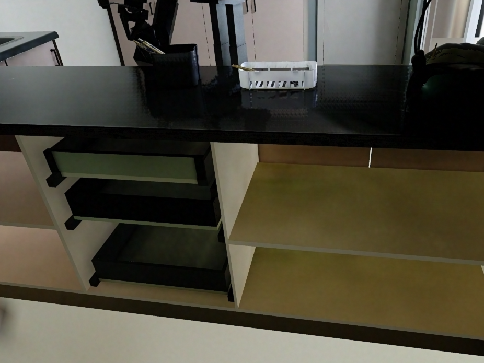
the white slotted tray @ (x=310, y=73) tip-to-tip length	0.8 feet
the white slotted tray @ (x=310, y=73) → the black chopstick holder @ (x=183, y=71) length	1.4 feet
